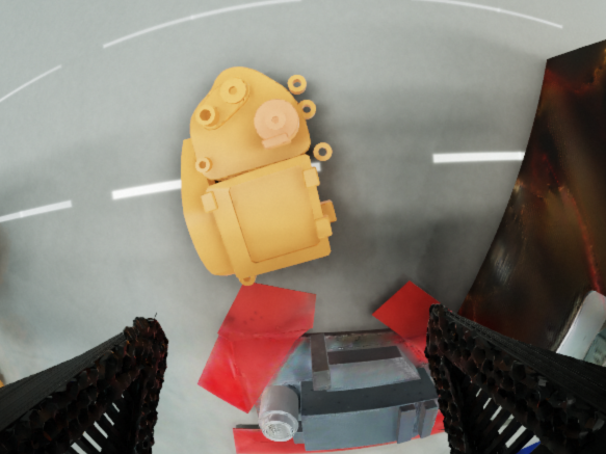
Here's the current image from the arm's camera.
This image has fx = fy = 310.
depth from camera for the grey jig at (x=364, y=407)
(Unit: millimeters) Around 151 mm
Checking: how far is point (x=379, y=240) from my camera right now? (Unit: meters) Around 0.163 m
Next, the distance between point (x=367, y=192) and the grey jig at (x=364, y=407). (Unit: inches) Around 4.8 in
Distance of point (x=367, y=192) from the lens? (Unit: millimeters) Around 158 mm
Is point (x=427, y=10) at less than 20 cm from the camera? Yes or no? Yes
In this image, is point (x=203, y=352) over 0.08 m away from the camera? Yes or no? Yes
